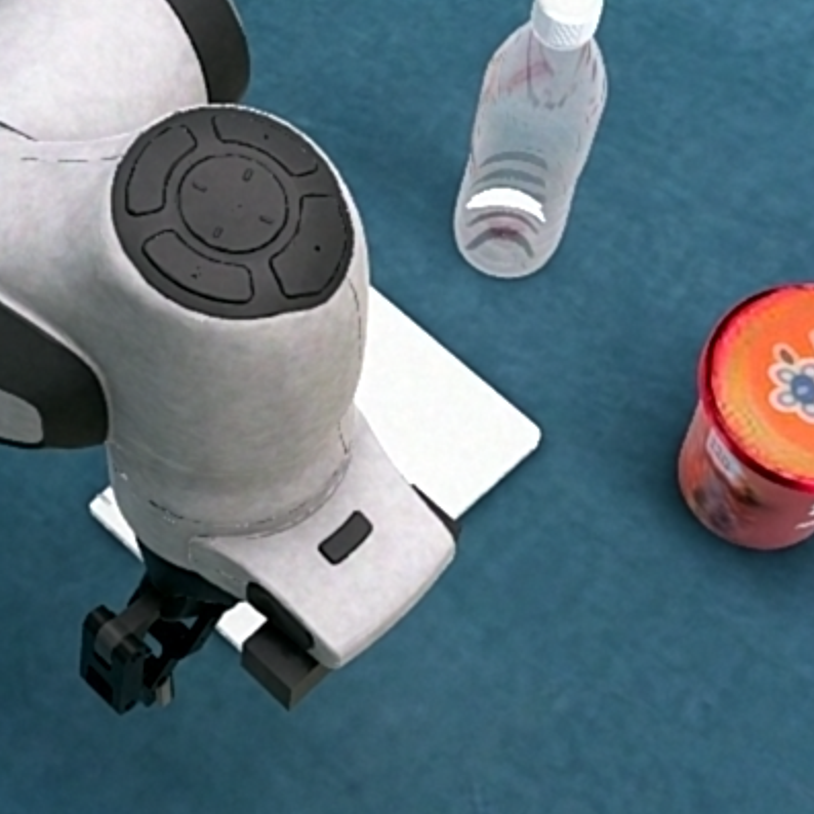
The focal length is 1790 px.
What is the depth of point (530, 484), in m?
1.003
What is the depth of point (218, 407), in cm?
53.2
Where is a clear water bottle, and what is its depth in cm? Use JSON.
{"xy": [540, 121], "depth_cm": 91.5}
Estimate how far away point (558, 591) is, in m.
0.977
